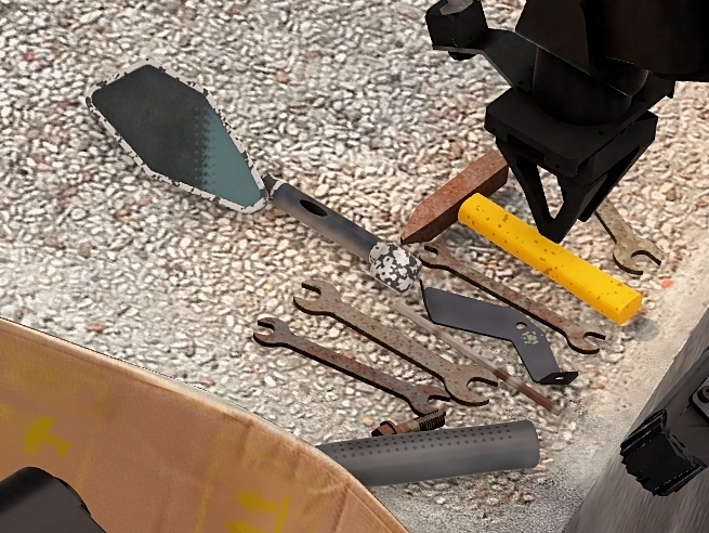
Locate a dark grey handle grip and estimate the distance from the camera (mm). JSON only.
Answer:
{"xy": [403, 452], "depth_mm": 2727}

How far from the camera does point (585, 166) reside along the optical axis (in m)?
2.776

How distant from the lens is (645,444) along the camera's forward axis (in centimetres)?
212.9

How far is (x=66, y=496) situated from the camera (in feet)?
7.393

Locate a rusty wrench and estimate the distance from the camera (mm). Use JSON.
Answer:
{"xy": [335, 307], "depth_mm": 2837}

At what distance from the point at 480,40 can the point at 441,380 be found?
0.647 feet

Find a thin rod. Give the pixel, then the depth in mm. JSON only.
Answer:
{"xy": [487, 365], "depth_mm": 2814}

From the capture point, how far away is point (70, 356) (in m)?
2.746

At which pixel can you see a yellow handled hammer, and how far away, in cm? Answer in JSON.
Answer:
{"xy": [467, 185], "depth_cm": 290.6}

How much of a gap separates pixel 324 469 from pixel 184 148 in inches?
11.61

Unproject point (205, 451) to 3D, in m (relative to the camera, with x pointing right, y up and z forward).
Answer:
(-0.082, -0.102, 2.733)

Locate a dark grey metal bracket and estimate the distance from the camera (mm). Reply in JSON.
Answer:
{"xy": [503, 323], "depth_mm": 2839}

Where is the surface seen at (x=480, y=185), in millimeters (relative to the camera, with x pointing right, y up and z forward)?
(74, 47, 2908)

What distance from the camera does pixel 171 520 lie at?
9.066 feet

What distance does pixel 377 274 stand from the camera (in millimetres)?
2843

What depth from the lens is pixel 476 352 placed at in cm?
282.0

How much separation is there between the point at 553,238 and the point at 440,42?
0.431 feet

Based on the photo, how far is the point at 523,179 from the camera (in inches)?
111.48
